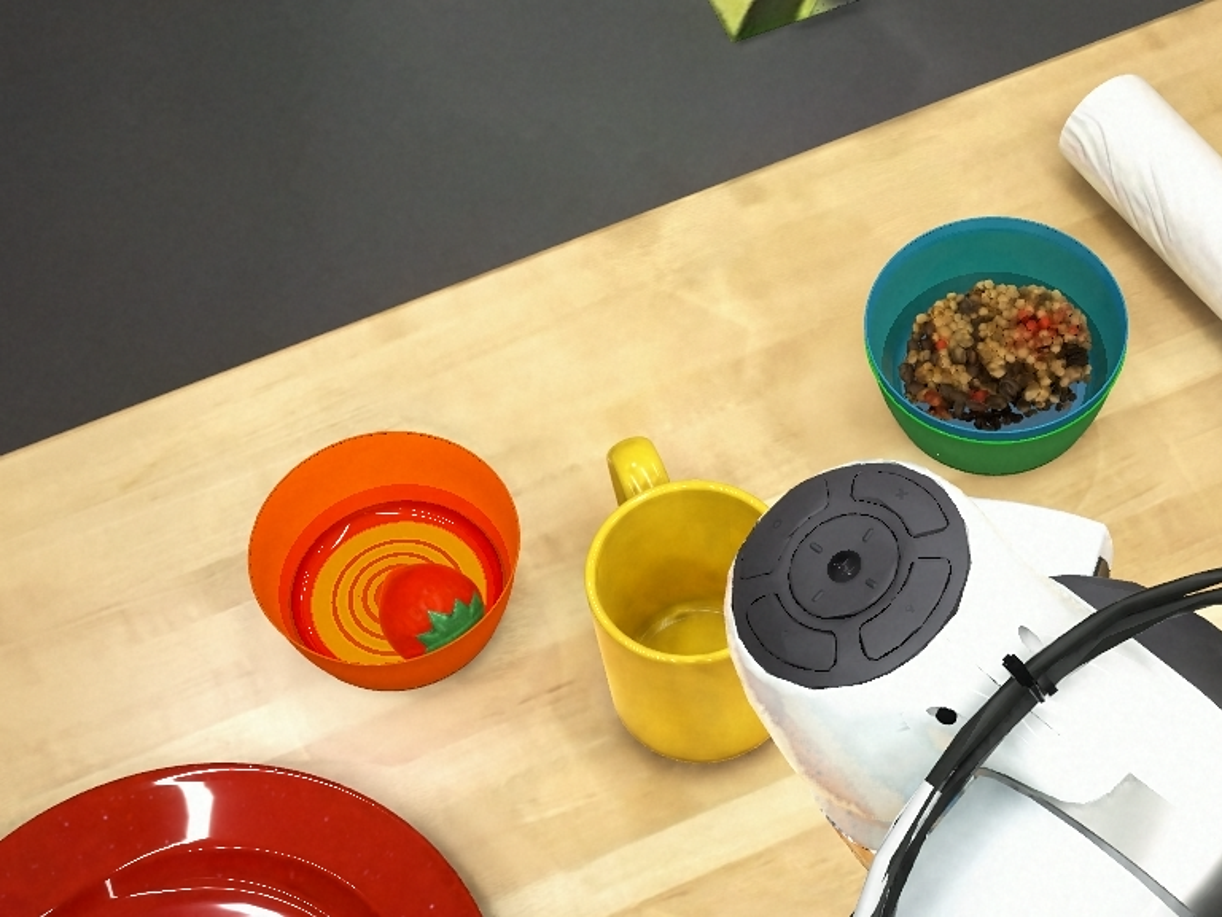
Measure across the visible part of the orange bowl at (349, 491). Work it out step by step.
Real size ≈ 11.7 cm
Opposite edges: (297, 649), (485, 461)
Apparent size = √((485 - 297)² + (649 - 461)²) = 266 px
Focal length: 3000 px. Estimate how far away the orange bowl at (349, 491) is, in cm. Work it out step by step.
Distance from the camera = focal length × real size / apparent size = 3000 × 11.7 / 266 = 132.0 cm
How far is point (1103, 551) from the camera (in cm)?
95.7
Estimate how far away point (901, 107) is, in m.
2.743
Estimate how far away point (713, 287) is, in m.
1.431
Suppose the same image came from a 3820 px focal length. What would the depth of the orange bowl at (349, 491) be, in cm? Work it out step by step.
Distance from the camera = focal length × real size / apparent size = 3820 × 11.7 / 266 = 168.0 cm
